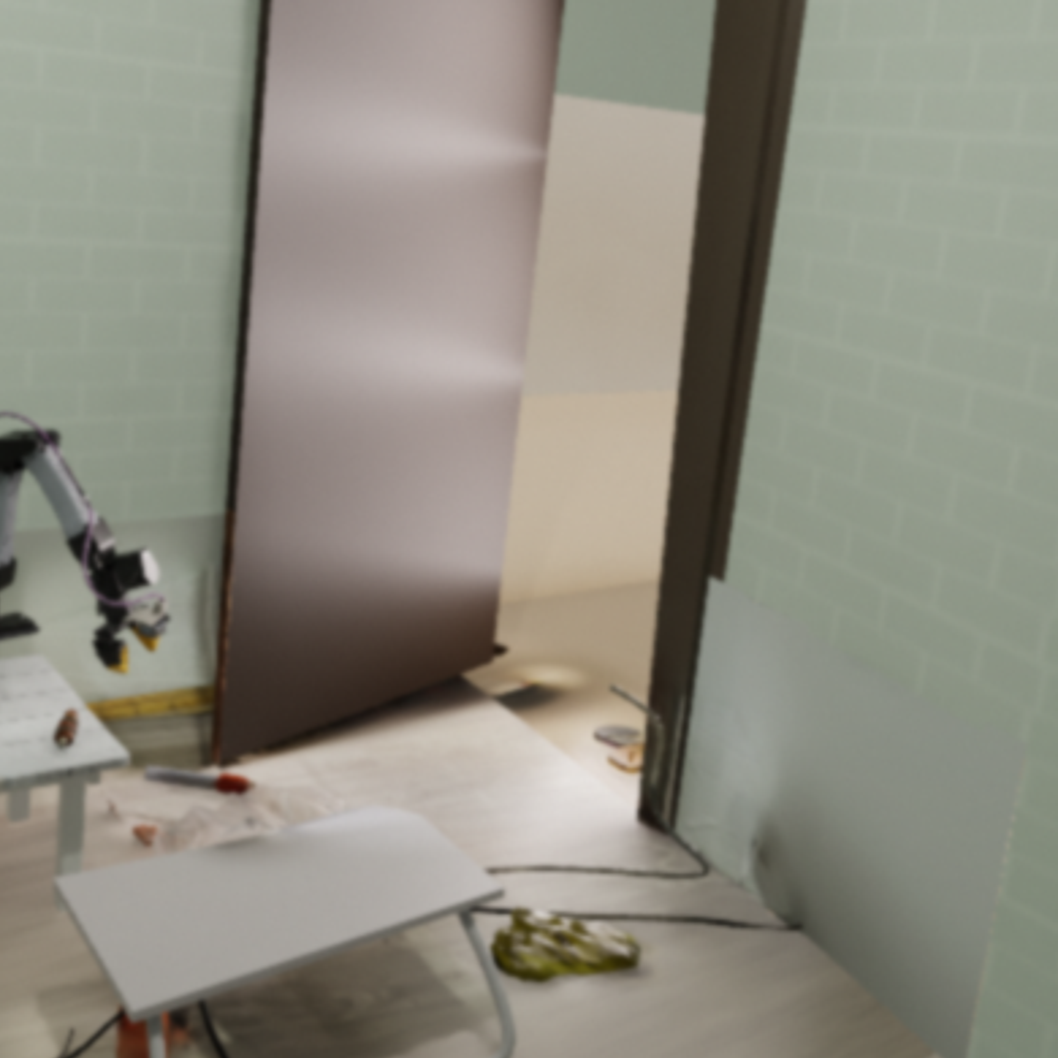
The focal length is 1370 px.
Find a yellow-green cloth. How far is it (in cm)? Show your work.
Position in the image: (579, 942)
Endpoints: (494, 938), (634, 966)
Size in the image = sqrt((634 - 494)^2 + (966 - 938)^2) = 143 px
Actual size ≈ 24.8 cm
Depth = focal length * actual size / size in the image = 1370 * 24.8 / 143 = 237.6 cm
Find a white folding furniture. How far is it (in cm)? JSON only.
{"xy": [362, 893], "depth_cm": 208.7}
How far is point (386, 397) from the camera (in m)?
3.166
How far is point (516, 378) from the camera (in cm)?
358.3
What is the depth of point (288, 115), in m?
2.742
